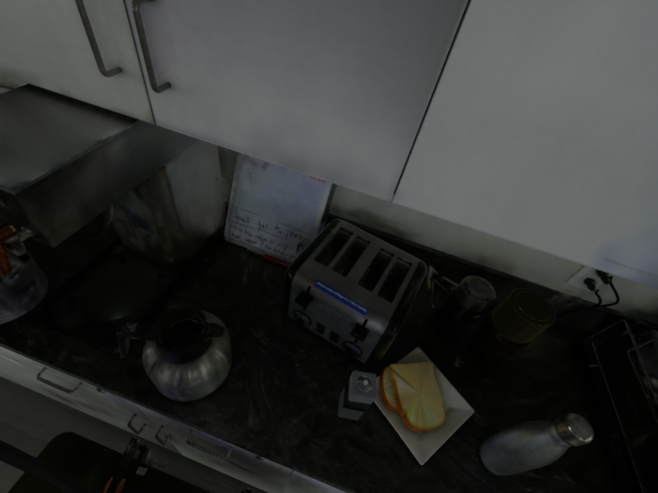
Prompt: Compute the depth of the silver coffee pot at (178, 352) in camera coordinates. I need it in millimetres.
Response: 574

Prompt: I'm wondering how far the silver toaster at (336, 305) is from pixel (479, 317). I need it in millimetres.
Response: 493

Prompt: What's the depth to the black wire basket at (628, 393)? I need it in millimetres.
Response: 721

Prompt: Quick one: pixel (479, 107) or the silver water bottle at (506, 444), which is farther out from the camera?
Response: silver water bottle at (506, 444)

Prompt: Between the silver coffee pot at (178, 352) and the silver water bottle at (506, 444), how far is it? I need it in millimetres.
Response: 630

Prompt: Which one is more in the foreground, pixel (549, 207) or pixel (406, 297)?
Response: pixel (549, 207)

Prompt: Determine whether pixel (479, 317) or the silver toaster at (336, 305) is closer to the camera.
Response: silver toaster at (336, 305)

